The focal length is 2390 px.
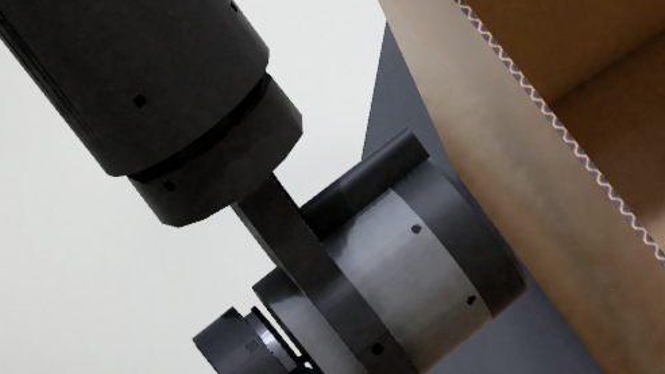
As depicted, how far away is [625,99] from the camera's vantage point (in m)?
1.212

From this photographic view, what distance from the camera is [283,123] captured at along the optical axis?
0.763m

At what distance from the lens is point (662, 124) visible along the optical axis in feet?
3.934

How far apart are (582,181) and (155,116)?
0.193 m

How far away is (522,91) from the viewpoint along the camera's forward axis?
2.851 feet

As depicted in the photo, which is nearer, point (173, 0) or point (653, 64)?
point (173, 0)

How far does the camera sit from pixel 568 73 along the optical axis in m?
1.211

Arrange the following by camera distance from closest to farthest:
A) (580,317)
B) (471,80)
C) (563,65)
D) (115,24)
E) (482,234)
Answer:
(115,24) < (482,234) < (471,80) < (580,317) < (563,65)

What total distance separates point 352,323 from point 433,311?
0.028m

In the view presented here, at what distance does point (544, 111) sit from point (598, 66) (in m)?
0.370

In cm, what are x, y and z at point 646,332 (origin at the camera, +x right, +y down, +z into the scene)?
(12.3, 5.7, 93.1)

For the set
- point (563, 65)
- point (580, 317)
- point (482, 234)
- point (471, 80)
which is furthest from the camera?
point (563, 65)

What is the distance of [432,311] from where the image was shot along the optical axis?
30.68 inches

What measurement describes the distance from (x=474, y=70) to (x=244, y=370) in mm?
219

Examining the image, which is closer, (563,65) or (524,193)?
(524,193)

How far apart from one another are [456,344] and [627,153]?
421mm

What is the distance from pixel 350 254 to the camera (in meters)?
0.782

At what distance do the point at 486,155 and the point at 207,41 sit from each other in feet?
1.124

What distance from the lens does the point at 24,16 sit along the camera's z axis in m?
0.729

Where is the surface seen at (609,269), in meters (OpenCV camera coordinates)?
(0.107, 0.032, 0.925)

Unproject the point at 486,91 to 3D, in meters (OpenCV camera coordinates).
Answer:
(0.061, -0.038, 0.948)

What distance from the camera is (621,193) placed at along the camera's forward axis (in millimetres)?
1186

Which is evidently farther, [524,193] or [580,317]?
[580,317]
